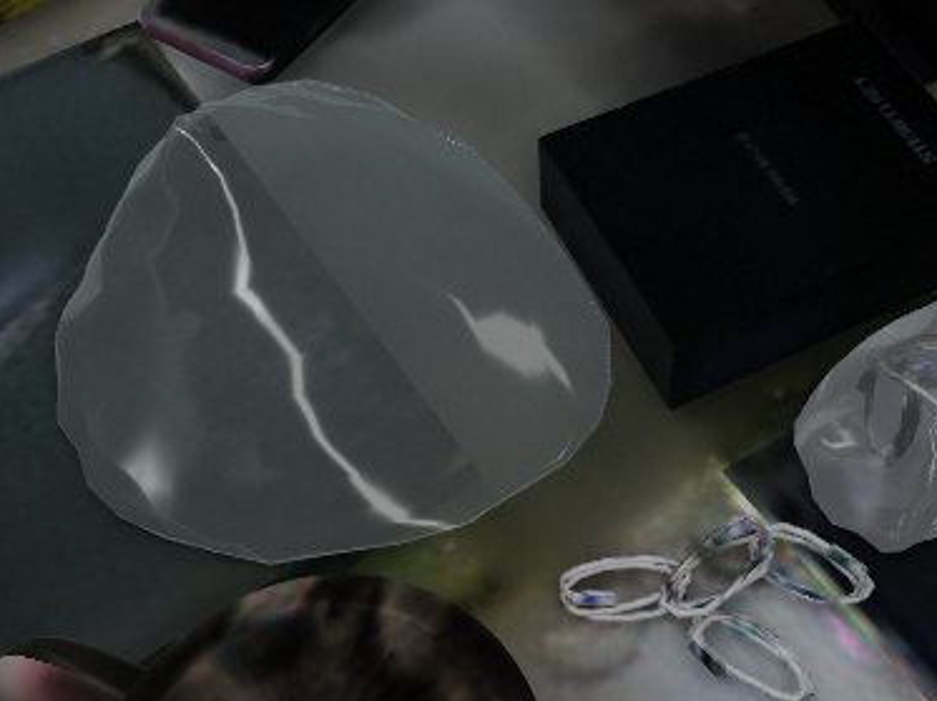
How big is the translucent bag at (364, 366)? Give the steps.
Physical size ≈ 19.8 cm
Opposite edges: (105, 233), (559, 466)
Size in pixels = √((559 − 105)² + (466 − 233)²) = 510 px
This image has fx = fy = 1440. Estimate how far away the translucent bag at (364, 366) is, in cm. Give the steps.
Depth = focal length × physical size / size in pixels = 1440 × 19.8 / 510 = 55.9 cm
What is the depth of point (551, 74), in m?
0.72
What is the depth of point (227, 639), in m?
0.33
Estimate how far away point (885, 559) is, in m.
0.56
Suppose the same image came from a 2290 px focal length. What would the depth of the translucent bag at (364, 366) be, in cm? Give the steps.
Depth = focal length × physical size / size in pixels = 2290 × 19.8 / 510 = 88.9 cm
